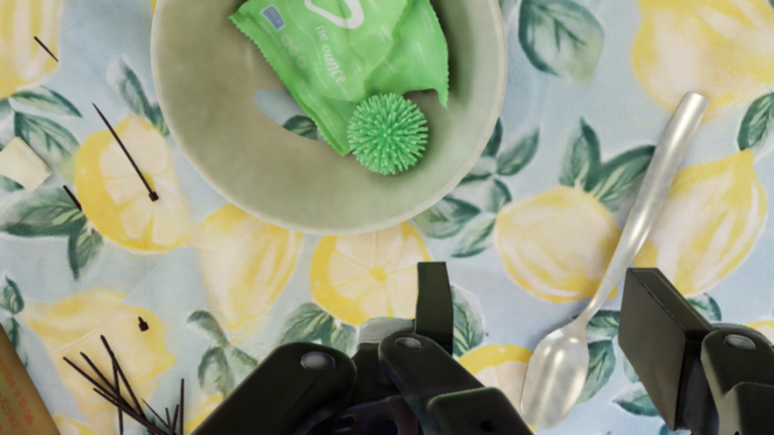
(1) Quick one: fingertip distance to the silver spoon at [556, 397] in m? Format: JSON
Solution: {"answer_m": 0.254}
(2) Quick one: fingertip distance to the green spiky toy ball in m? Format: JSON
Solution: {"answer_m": 0.155}
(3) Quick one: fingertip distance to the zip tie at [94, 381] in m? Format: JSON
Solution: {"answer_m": 0.322}
